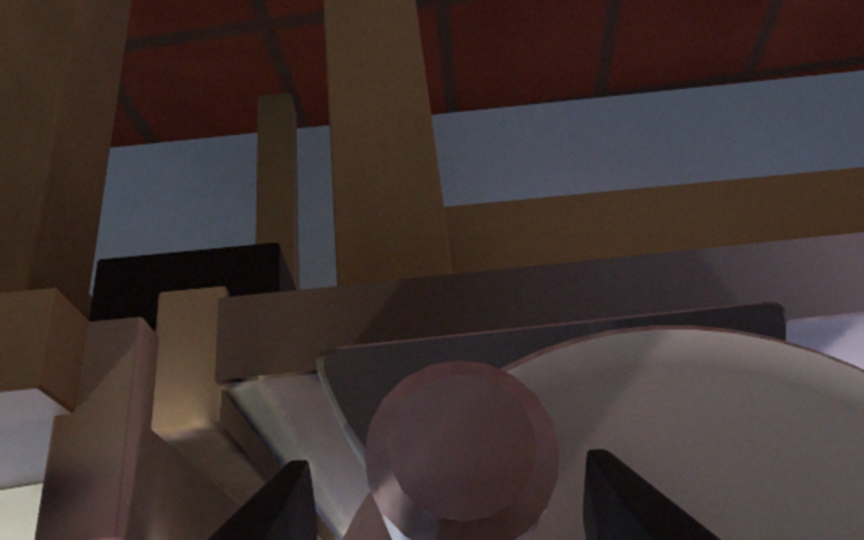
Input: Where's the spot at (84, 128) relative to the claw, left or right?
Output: Left
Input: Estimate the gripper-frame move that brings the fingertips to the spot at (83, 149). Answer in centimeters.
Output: Left 16.2 centimeters, down 1.5 centimeters, forward 24.0 centimeters
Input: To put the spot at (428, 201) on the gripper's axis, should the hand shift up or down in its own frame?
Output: Down
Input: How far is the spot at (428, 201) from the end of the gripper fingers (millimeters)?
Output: 224 millimeters
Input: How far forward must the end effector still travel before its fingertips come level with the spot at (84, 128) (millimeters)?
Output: 248 millimeters
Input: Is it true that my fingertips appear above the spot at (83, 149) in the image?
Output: No
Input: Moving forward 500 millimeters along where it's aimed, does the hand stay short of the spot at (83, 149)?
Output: No
